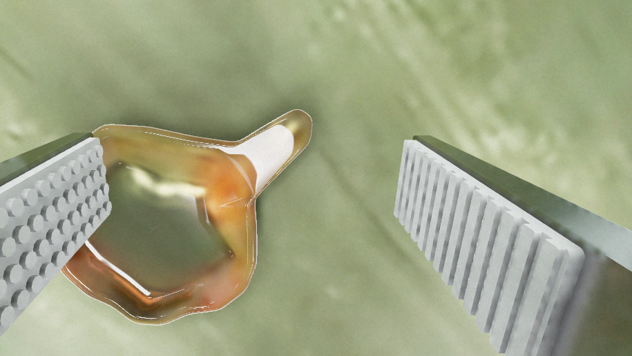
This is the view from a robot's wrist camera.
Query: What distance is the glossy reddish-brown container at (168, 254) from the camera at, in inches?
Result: It's 5 inches away.
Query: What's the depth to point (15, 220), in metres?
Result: Maybe 0.06 metres.
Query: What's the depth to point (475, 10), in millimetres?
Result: Depth: 147 millimetres.
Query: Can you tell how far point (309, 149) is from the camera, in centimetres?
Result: Close to 15 centimetres.
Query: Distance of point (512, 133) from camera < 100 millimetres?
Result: No
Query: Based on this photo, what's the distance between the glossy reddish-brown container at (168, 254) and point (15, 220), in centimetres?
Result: Close to 8 centimetres.
